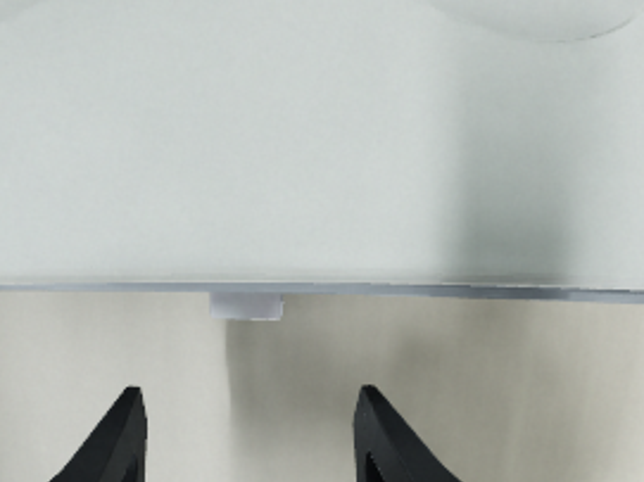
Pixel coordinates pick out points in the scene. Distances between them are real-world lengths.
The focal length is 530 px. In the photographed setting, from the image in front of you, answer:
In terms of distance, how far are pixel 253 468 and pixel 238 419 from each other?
0.75 inches

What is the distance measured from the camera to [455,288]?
0.344 feet

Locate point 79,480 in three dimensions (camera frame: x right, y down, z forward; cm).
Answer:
(-3.8, 3.8, 7.2)

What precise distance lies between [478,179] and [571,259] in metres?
0.03

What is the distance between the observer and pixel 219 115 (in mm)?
83

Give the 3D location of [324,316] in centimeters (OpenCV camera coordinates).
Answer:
(0.1, 2.3, 16.4)

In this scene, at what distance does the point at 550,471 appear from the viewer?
0.596 ft

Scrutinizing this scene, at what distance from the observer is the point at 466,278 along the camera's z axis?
92 millimetres

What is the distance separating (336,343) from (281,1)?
10.9cm

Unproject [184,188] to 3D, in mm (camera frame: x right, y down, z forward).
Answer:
(-22, -9, 83)

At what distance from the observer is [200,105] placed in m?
0.08

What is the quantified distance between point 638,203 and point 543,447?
12.1cm

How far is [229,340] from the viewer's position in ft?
0.53

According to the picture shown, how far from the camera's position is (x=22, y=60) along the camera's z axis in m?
0.08

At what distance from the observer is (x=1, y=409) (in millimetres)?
150

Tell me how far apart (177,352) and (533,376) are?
12.3cm

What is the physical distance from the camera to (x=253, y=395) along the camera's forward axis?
162 millimetres
